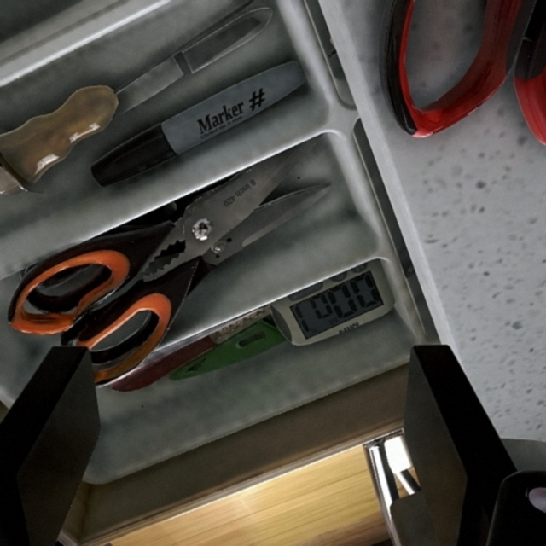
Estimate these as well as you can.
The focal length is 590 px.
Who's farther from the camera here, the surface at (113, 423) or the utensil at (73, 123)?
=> the surface at (113, 423)
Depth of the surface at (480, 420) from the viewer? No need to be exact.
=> 0.09 m
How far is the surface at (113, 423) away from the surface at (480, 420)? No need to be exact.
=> 0.44 m
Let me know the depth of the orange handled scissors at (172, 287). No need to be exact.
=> 0.37 m
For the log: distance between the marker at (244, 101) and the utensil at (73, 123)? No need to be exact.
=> 0.10 m
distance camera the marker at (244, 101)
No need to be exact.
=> 0.34 m
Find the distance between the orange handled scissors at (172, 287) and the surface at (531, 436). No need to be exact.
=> 0.22 m
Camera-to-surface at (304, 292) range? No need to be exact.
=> 0.41 m
